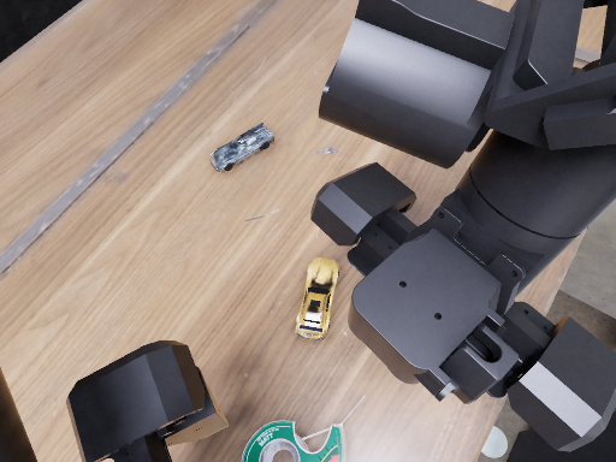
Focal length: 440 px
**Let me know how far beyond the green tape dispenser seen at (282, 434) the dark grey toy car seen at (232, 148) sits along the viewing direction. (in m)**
The gap is 0.149 metres.

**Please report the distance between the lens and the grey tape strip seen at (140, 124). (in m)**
The grey tape strip seen at (140, 124) sits about 0.529 metres away.

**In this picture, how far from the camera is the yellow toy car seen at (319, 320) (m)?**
The depth is 0.384 metres.

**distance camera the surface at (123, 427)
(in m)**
It's about 0.203 metres away.

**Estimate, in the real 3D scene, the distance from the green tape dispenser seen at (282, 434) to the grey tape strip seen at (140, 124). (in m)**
Around 0.388 metres.

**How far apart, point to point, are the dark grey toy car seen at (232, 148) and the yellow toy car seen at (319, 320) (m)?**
It comes to 0.218 metres.

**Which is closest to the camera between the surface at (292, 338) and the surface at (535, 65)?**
The nearer one is the surface at (535, 65).

